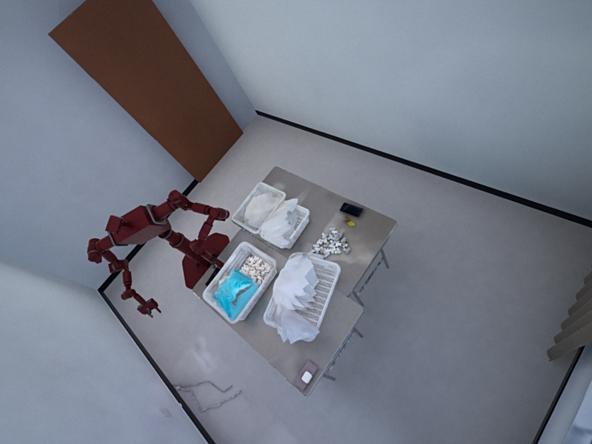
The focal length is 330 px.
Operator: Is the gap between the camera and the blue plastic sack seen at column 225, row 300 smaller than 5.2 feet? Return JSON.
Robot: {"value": false}
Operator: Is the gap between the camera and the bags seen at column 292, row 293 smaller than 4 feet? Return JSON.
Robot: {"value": false}
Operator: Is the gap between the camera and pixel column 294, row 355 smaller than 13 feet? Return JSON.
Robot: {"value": true}
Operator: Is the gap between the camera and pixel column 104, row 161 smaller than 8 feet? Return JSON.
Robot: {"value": false}
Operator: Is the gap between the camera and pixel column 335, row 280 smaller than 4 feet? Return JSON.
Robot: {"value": false}
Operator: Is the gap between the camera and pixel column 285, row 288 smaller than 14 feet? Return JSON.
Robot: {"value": true}
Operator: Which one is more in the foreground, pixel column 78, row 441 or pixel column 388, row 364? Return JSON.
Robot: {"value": "pixel column 78, row 441"}
